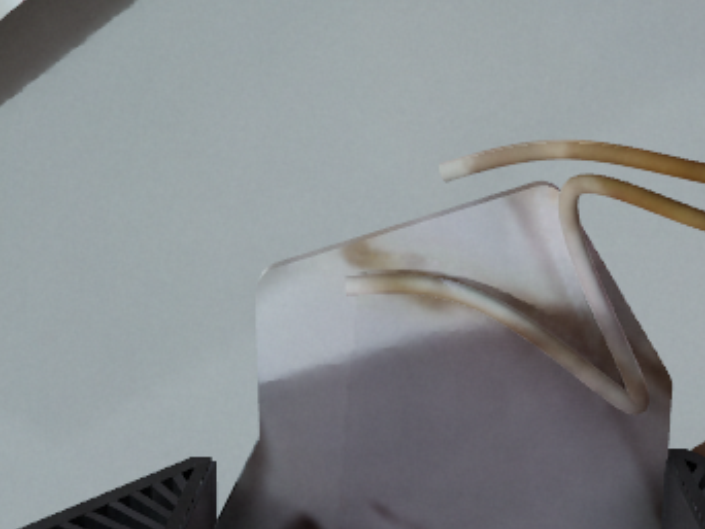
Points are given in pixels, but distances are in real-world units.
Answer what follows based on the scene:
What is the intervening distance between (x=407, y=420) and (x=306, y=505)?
16mm

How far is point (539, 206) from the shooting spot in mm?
155

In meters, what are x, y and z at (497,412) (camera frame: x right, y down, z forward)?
(0.017, 0.017, 0.161)

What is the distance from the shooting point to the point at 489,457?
0.533 feet

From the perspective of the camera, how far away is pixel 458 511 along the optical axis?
16.4cm

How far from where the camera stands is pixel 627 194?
0.151 metres

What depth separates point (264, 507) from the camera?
16.5 cm

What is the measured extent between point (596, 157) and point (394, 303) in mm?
28

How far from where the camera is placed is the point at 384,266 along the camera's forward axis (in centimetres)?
15.7

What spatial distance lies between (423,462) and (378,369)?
1.2 centimetres

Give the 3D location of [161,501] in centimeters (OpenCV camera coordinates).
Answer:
(-2.1, 2.6, 15.7)

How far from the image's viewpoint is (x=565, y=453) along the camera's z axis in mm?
162

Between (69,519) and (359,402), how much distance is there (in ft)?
0.113

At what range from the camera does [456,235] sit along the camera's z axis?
15.6 centimetres

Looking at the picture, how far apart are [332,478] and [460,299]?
0.026m

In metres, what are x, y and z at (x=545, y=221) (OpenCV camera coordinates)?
(0.021, -0.005, 0.155)

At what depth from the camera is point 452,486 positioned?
0.164m
